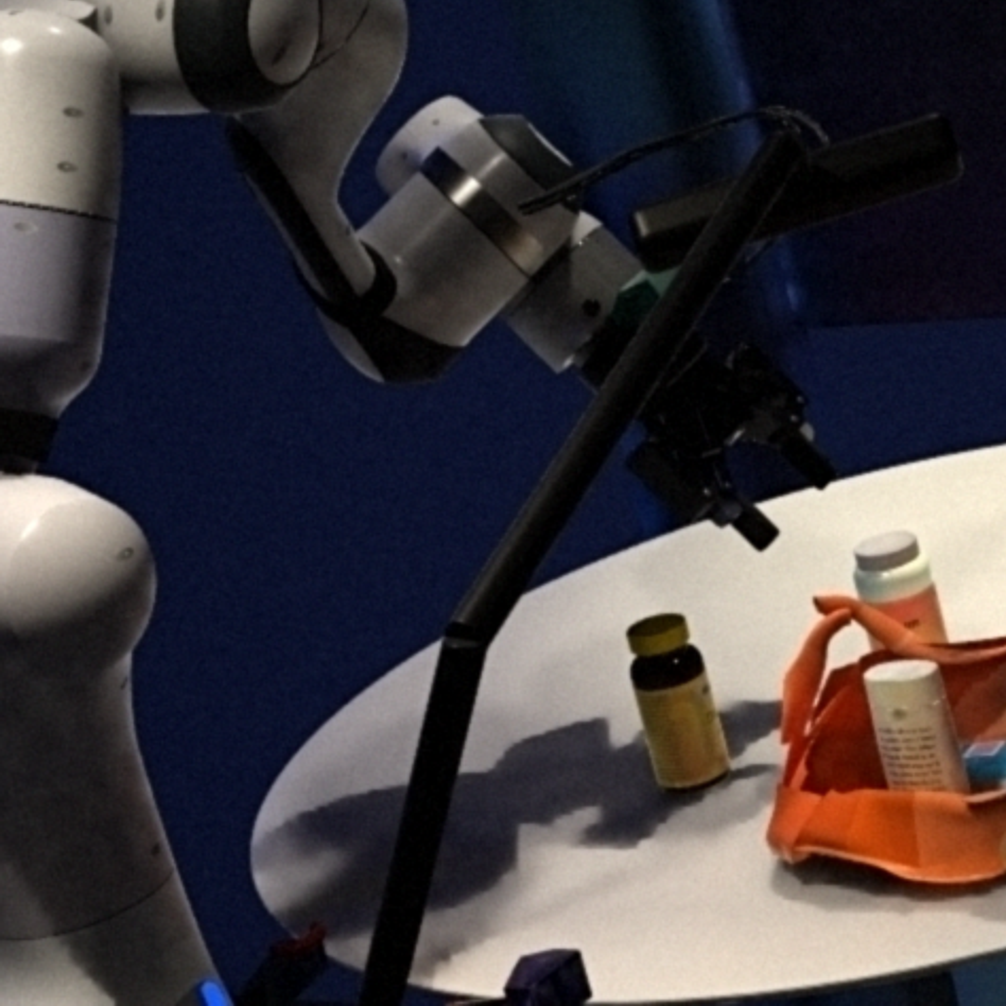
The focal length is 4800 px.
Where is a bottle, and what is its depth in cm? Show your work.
Pixel: (675, 699)
Edge pixels: (663, 654), (698, 791)
Span in the image = √((698 − 663)² + (791 − 654)²) = 141 px
Actual span ≈ 9.2 cm
Depth = focal length × actual span / span in the image = 4800 × 9.2 / 141 = 313.2 cm
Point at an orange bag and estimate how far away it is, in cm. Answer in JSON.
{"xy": [998, 695], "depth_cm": 295.1}
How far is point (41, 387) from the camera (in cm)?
254.3
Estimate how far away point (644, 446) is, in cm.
301.8
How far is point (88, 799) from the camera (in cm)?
255.8
